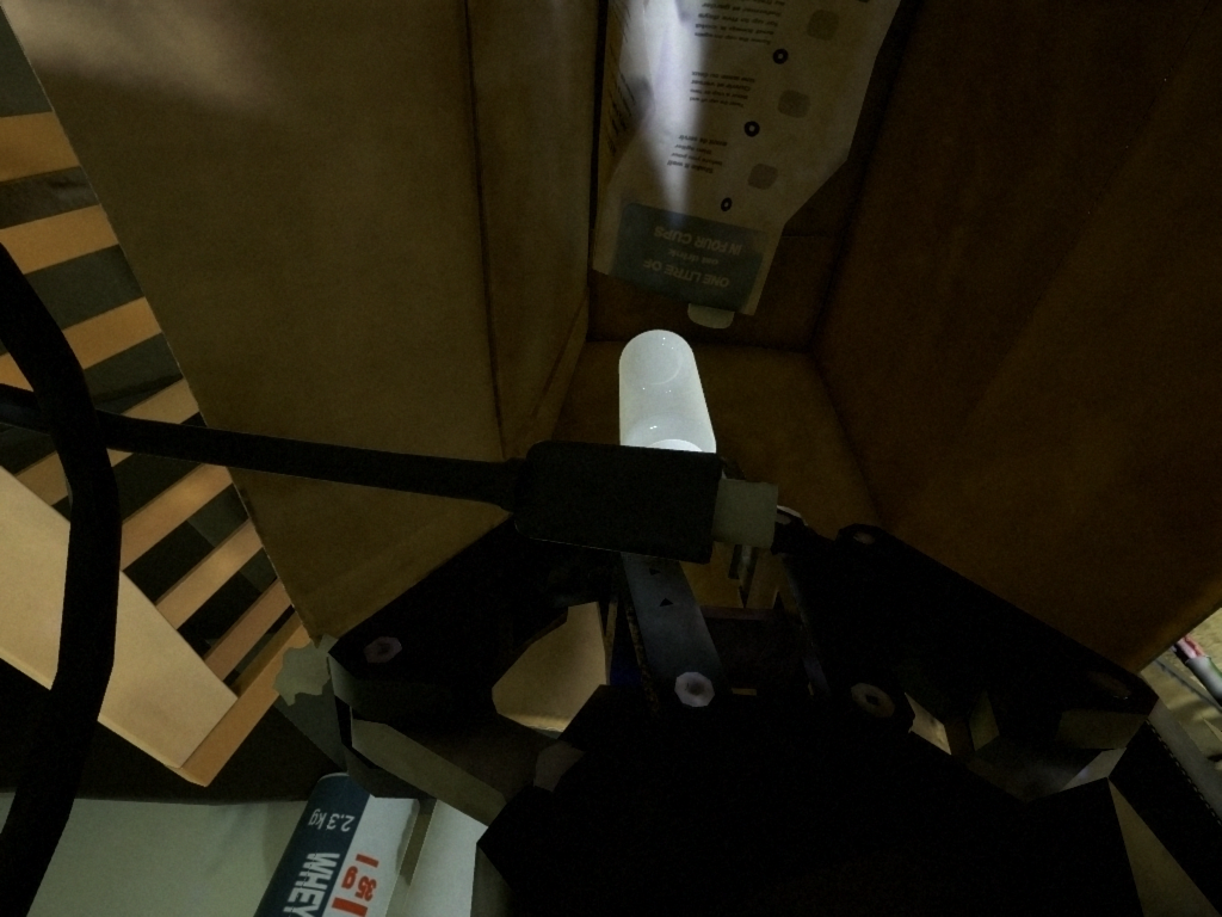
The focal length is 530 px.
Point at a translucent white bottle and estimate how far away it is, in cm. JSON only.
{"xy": [656, 397], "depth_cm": 18.5}
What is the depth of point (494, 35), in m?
0.14
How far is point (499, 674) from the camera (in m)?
0.11
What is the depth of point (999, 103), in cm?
17.9
